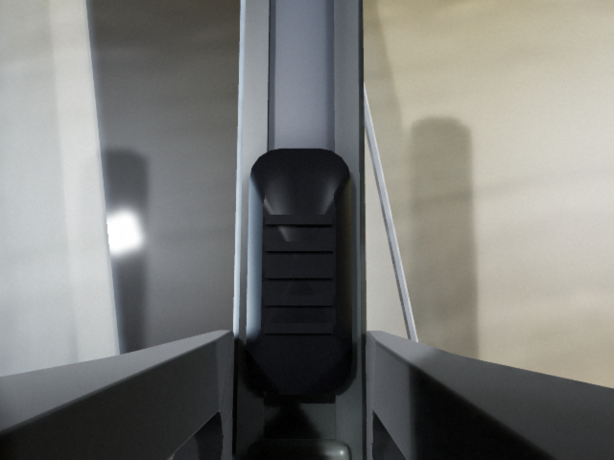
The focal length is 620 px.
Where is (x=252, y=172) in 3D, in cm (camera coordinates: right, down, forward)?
(-0.9, -0.9, 9.7)

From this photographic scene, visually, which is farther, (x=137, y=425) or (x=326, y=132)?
(x=326, y=132)

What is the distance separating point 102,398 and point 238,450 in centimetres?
5.4

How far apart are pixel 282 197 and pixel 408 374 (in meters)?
0.043

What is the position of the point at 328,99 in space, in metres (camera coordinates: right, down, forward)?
(0.004, -0.022, 0.104)

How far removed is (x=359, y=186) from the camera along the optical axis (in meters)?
0.099

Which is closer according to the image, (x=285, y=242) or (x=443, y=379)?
(x=443, y=379)

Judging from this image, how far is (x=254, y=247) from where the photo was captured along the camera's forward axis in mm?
94

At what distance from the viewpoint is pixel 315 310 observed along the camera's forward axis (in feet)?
0.297

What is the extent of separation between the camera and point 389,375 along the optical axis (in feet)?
0.224

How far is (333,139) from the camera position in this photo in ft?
0.339

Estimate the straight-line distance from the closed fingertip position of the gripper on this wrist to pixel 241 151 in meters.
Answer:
0.036

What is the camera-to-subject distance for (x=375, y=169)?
0.152 meters

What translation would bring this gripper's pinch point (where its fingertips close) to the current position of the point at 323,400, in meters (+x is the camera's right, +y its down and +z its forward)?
(0.004, 0.005, -0.002)

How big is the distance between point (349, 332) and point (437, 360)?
3.4 cm

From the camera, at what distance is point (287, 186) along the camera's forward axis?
3.69 inches

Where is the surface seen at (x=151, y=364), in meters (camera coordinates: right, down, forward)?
(-0.014, 0.012, 0.057)

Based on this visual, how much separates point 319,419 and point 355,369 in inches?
0.40

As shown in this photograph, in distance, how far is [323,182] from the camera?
3.69 inches

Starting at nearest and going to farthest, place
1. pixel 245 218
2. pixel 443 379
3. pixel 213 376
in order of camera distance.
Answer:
pixel 443 379 → pixel 213 376 → pixel 245 218

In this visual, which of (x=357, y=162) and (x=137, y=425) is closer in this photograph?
(x=137, y=425)

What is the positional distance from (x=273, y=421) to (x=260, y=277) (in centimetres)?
2.4

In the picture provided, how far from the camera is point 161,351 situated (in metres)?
0.067

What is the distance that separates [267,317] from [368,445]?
0.077 ft

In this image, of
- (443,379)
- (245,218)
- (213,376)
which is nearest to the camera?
(443,379)

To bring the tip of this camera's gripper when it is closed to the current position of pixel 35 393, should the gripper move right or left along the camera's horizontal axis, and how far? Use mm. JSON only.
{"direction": "left", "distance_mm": 18}
